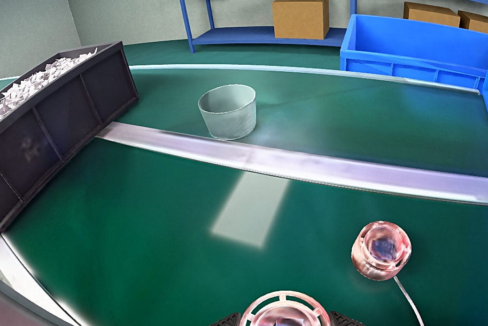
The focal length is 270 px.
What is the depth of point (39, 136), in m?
0.355
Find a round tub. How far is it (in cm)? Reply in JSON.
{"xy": [229, 102], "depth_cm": 47.5}
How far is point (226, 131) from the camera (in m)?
0.411
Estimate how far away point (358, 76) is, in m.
0.561
